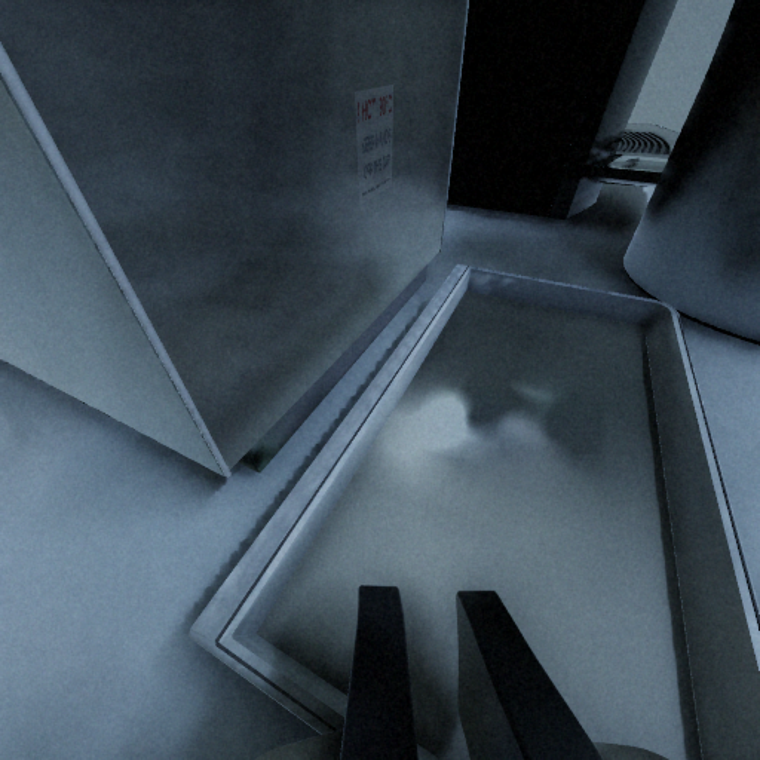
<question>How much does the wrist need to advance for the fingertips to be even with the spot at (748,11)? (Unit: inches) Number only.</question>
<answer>3</answer>
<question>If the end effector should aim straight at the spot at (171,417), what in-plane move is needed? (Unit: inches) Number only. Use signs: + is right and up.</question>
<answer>[-2, +1]</answer>
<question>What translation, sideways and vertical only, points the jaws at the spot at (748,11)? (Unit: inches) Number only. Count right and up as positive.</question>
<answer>[+6, +8]</answer>
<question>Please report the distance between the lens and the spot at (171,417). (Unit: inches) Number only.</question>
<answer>3</answer>
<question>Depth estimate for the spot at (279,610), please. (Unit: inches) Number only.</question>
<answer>3</answer>
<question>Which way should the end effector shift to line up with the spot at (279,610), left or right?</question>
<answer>left</answer>
